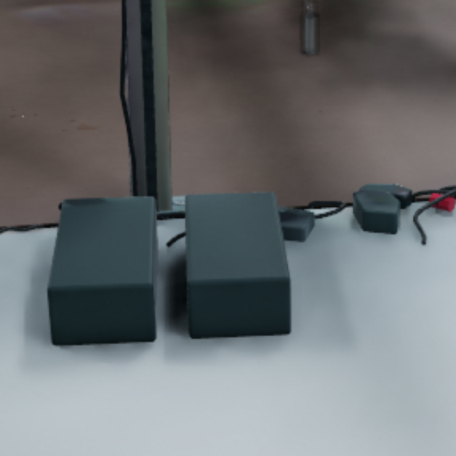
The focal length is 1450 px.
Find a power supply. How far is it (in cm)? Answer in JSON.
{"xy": [106, 262], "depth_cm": 125.8}
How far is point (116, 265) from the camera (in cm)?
125.2
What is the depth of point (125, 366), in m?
1.21
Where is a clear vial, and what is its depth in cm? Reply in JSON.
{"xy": [312, 46], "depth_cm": 200.2}
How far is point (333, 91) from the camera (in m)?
1.87
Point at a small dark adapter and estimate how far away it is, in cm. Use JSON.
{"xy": [369, 209], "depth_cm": 146.0}
